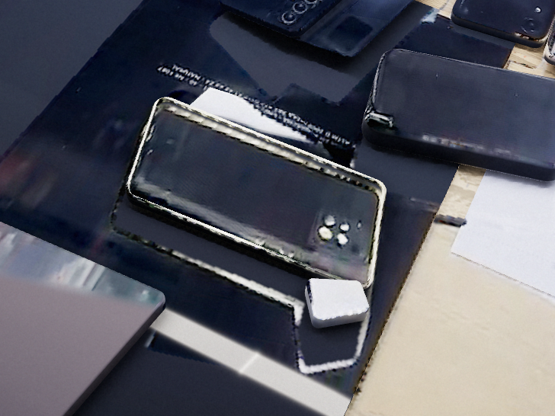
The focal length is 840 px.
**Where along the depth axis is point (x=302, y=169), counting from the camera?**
55.8cm

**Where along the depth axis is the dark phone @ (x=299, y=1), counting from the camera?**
61.1cm

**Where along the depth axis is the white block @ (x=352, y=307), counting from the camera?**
50.2cm

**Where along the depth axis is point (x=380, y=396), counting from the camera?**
49.4cm

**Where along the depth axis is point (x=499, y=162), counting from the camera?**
56.2cm

